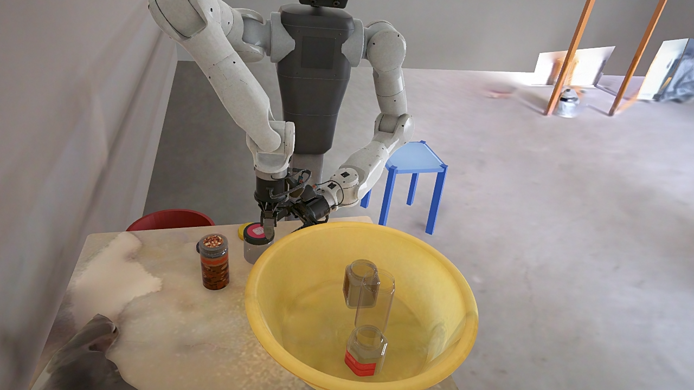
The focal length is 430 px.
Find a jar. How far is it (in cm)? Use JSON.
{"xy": [211, 276], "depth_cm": 100.3}
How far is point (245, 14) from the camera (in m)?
1.08
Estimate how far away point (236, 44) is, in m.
1.06
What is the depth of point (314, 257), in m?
1.06
